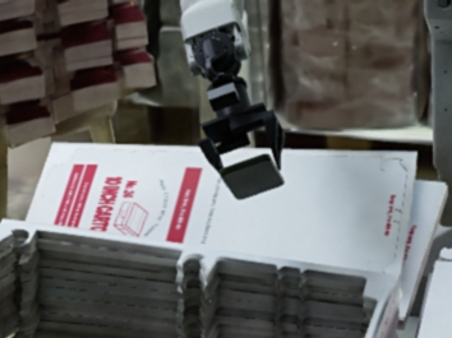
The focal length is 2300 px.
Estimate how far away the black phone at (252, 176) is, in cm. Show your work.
Actual size ≈ 8.1 cm
Endpoints: (226, 186), (276, 168)
Apparent size = sqrt((276 - 226)^2 + (186 - 168)^2) = 53 px
Depth = focal length * actual size / apparent size = 2300 * 8.1 / 53 = 351.5 cm
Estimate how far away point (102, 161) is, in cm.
404.7
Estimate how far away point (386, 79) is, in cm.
511.9
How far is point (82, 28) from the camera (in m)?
4.661
